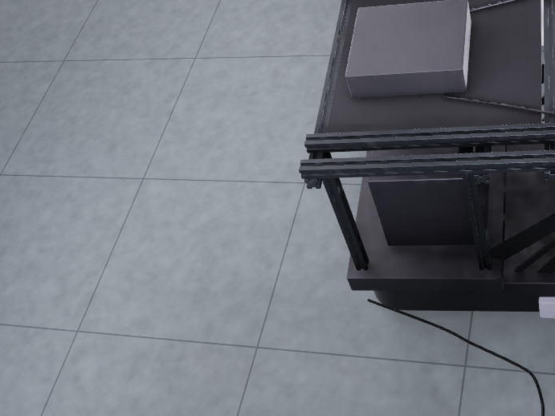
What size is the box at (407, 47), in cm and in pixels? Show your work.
True size ≈ 26.9 cm
Edges: (349, 51), (469, 44)
Apparent size = √((469 - 349)² + (51 - 44)²) = 120 px
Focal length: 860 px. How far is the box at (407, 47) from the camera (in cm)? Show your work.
Distance = focal length × true size / apparent size = 860 × 26.9 / 120 = 192.8 cm
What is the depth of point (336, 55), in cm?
206.2
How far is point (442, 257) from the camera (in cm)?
221.6
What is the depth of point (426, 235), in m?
2.211
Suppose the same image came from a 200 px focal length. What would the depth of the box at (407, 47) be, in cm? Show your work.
Distance = focal length × true size / apparent size = 200 × 26.9 / 120 = 44.8 cm
